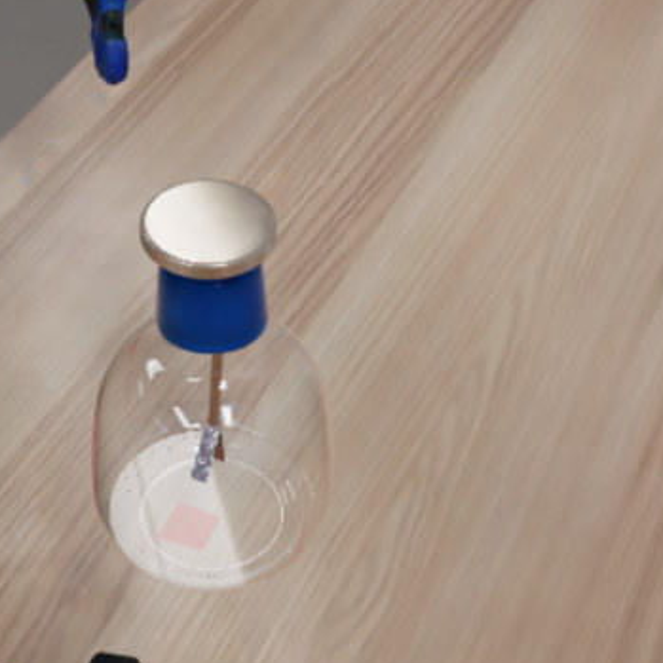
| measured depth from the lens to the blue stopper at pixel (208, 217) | 54.0 cm |
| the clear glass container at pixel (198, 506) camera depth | 57.4 cm |
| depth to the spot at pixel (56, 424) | 67.9 cm |
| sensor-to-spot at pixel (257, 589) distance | 62.3 cm |
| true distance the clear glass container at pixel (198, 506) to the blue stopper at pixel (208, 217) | 10.8 cm |
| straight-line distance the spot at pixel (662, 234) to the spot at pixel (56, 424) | 31.8 cm |
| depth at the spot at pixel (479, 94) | 87.2 cm |
